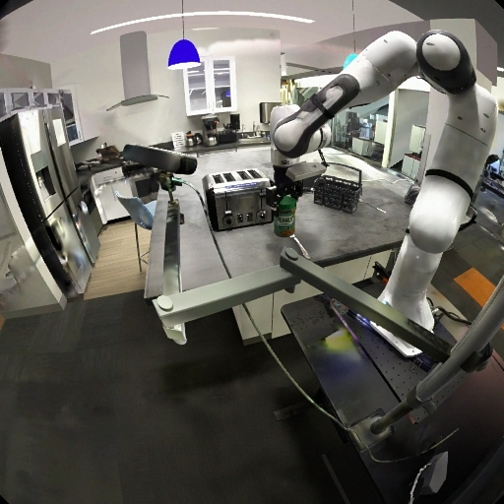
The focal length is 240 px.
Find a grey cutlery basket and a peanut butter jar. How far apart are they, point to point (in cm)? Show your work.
Grey cutlery basket: pixel (346, 194), depth ~ 104.1 cm
Peanut butter jar: pixel (288, 219), depth ~ 76.9 cm
Difference in the image plane ~ 35.6 cm
Depth difference = 104.1 - 76.9 = 27.2 cm
Total distance = sqrt(difference in the image plane**2 + depth difference**2) = sqrt(35.6**2 + 27.2**2) = 44.8 cm
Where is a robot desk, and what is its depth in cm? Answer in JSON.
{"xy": [419, 405], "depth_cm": 25.0}
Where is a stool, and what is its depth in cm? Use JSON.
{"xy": [136, 210], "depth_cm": 162.8}
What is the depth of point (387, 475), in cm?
28.8
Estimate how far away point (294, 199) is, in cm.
76.9
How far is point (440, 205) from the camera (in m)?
0.34
